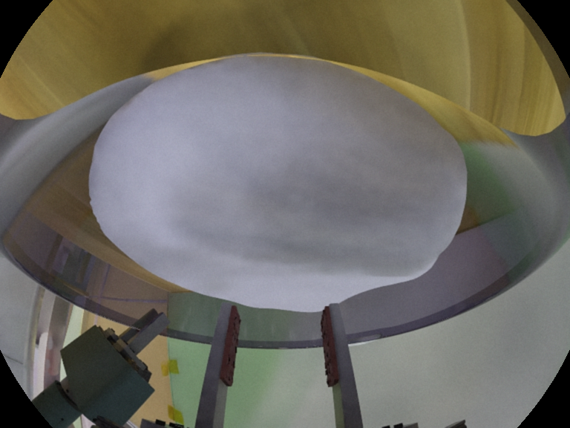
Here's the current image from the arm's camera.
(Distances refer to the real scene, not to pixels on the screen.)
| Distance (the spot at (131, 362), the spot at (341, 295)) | 222 mm. |
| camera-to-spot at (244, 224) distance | 84 mm. |
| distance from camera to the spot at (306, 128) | 66 mm. |
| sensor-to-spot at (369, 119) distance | 65 mm. |
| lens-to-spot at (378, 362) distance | 305 mm. |
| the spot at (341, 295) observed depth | 206 mm. |
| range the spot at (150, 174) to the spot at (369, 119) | 87 mm. |
